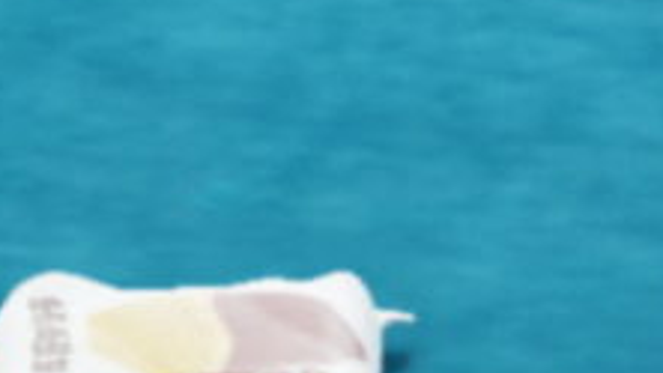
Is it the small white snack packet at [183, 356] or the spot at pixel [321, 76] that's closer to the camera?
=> the small white snack packet at [183, 356]
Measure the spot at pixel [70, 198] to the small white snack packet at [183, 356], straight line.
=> 0.17 metres
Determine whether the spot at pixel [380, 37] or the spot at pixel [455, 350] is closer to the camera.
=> the spot at pixel [455, 350]
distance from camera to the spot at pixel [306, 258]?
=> 1.18 metres
